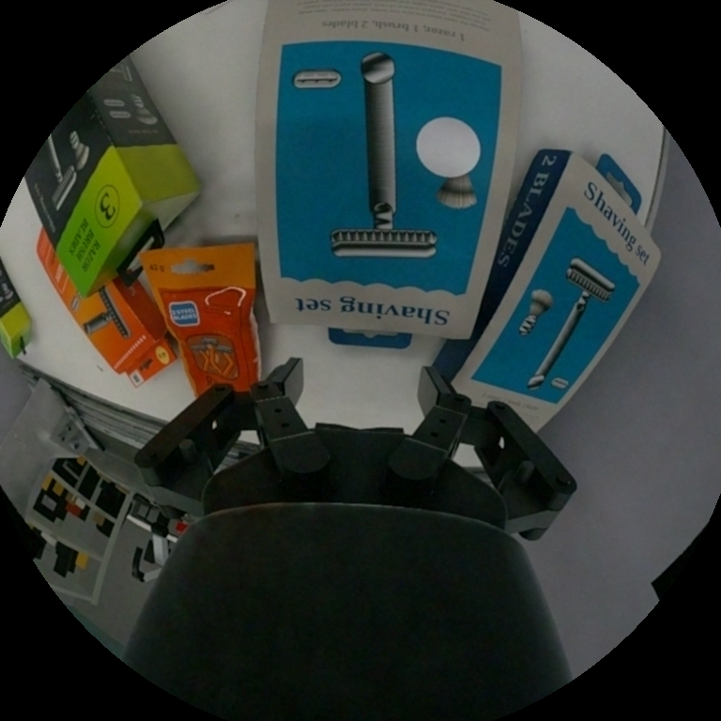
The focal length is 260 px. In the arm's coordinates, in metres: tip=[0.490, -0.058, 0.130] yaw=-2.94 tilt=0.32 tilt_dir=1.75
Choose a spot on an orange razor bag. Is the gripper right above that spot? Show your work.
Orange razor bag: pixel (232, 353)
Where the gripper would land: (363, 340)
Offset right in the image: about -0.092 m
Offset up in the image: about -0.004 m
Image right, in the arm's axes = (cos(yaw), sin(yaw)) = (cos(-2.94), sin(-2.94)) = (-0.980, -0.200)
Image up, in the arm's axes = (-sin(yaw), cos(yaw)) = (0.200, -0.980)
Move = offset right * image right + offset up * image up = -0.092 * (-0.980, -0.200) + (-0.004) * (0.200, -0.980) = (0.089, 0.022) m
Goal = tip + move = (0.490, -0.058) + (0.089, 0.022) = (0.579, -0.036) m
Length of the move = sqrt(0.089^2 + 0.022^2) = 0.092 m
Lined up (within 0.02 m)? 0.092 >= 0.02, so no
